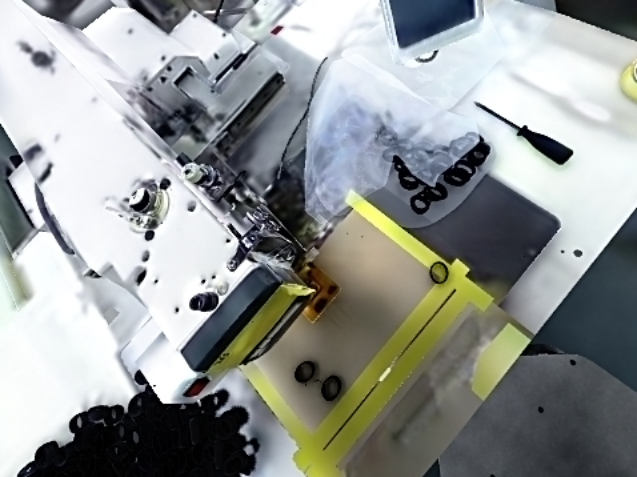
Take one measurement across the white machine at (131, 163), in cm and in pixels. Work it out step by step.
True size ≈ 64.1 cm
Edges: (36, 229), (282, 60)
Size in pixels = √((282 - 36)² + (229 - 60)²) = 298 px
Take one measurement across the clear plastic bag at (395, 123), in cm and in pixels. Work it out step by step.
True size ≈ 32.2 cm
Edges: (308, 119), (482, 128)
Size in pixels = √((482 - 308)² + (128 - 119)²) = 174 px
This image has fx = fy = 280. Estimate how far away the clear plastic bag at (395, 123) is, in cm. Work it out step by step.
Distance = focal length · true size / size in pixels = 280 · 32.2 / 174 = 51.8 cm
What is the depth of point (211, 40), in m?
0.679
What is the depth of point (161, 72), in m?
0.617
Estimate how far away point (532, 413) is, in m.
0.678
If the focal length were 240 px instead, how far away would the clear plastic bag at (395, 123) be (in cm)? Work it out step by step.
Distance = focal length · true size / size in pixels = 240 · 32.2 / 174 = 44.4 cm
